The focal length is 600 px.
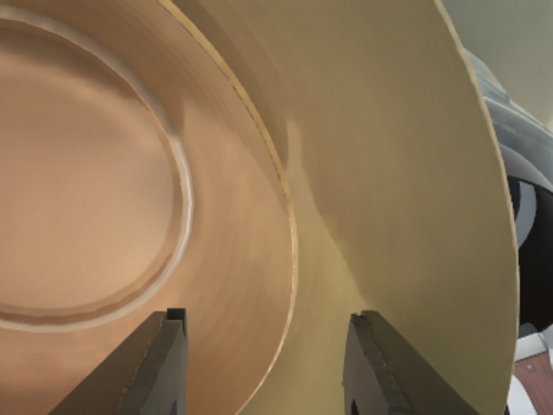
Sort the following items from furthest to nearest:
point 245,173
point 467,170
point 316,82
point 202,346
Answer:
point 202,346 → point 245,173 → point 316,82 → point 467,170

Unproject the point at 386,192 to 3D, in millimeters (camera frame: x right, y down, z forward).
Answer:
(16, -2, 89)

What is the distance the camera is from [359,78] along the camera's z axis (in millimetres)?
78

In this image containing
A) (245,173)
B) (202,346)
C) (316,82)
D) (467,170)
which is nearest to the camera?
(467,170)

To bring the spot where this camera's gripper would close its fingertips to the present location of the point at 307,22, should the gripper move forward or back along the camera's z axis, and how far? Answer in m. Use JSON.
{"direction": "back", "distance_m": 0.017}

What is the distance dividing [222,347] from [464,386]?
60 mm

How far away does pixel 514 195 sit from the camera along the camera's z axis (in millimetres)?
479

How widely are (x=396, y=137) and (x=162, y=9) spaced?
3.8 centimetres

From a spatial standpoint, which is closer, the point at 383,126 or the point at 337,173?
the point at 383,126

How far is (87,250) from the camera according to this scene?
0.142 m

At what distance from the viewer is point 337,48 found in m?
0.078

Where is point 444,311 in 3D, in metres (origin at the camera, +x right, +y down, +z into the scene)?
(0.024, 0.015, 0.085)

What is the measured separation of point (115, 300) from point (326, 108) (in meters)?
0.081

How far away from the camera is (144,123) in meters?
0.126

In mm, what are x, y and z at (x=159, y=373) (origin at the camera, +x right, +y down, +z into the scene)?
(-14, 20, 72)

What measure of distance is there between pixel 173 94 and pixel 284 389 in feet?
0.215

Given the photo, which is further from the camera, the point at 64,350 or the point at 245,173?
the point at 64,350

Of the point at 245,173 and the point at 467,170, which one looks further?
the point at 245,173

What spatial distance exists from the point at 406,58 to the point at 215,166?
6.3cm

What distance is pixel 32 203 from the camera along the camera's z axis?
0.445 ft

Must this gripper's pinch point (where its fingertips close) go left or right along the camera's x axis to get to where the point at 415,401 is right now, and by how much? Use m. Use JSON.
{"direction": "right", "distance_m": 0.017}

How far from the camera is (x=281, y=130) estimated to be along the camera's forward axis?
0.375 ft

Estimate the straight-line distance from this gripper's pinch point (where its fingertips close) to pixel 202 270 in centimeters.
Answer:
4.2

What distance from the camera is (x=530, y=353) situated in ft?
1.624

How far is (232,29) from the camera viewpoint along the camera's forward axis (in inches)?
4.09

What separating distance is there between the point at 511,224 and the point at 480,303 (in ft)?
0.050

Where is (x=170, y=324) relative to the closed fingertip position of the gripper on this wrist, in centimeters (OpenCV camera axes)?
(-1.4, -0.4, -0.9)
